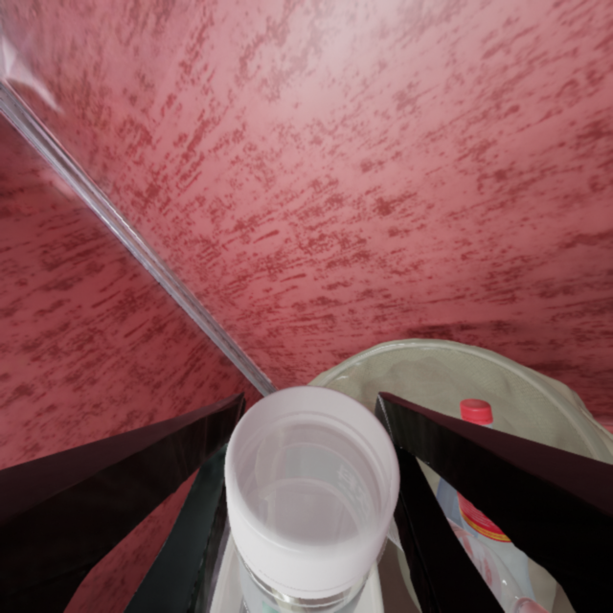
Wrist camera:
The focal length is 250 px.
At what distance from the camera does the point at (291, 283) appear?
Options: 46.6cm | 23.1cm
Answer: 46.6cm
Work out how far the point at (310, 307) is from the camera's viewpoint.
Options: 92.7cm | 48.9cm
Answer: 48.9cm
At what distance from the camera does the point at (573, 21) appear?
Options: 33.7cm | 17.5cm
Answer: 17.5cm
Looking at this photo, what's the depth of the point at (93, 199)?
Options: 114.3cm | 52.9cm
Answer: 52.9cm
Camera distance of the point at (142, 95)?
Options: 123.8cm | 18.5cm | 65.7cm | 34.9cm
Answer: 34.9cm
i need the depth for the point at (100, 246)
Options: 55.1cm | 250.0cm | 117.3cm
Answer: 55.1cm
